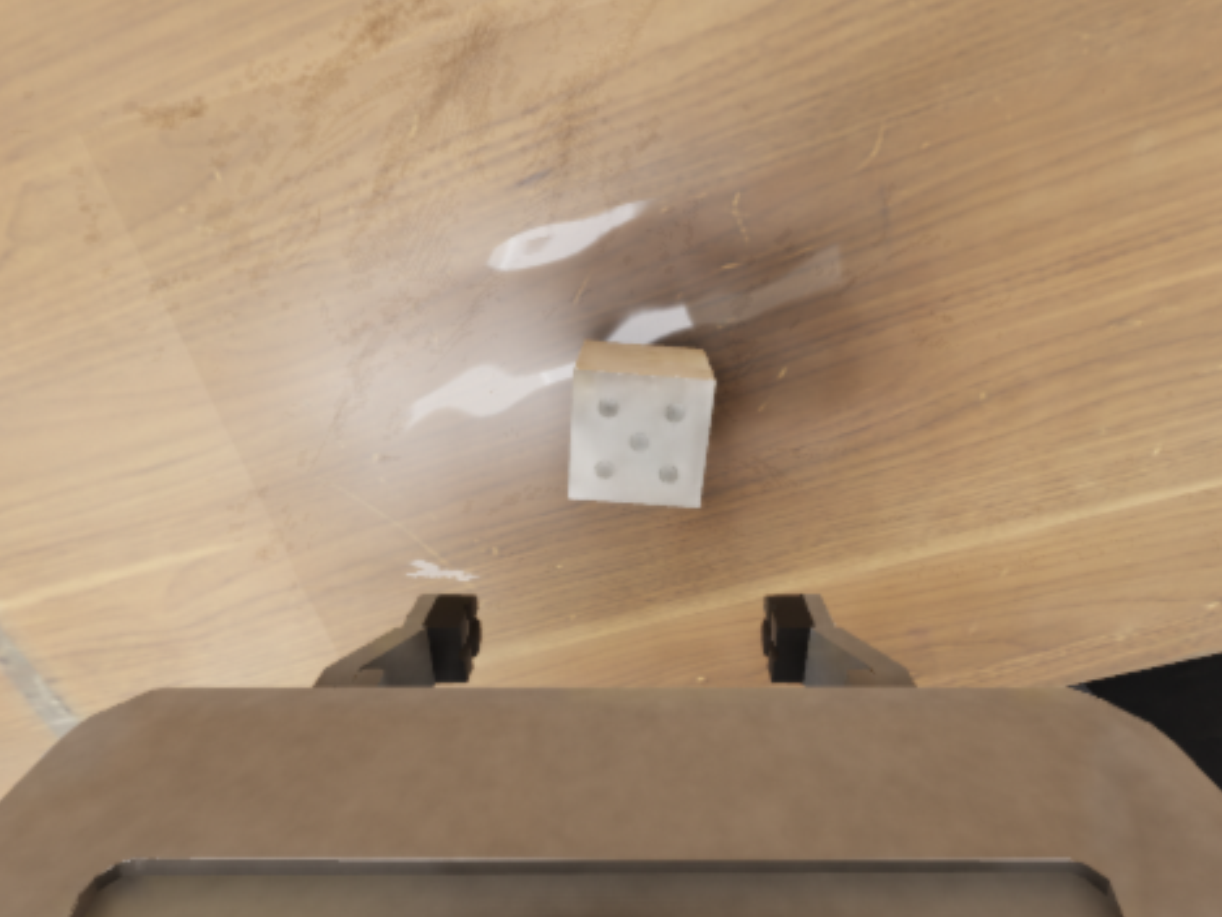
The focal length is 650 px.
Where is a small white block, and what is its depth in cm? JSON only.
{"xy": [642, 459], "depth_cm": 25.5}
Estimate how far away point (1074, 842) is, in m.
0.098
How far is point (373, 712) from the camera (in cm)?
12.1
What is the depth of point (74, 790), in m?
0.106
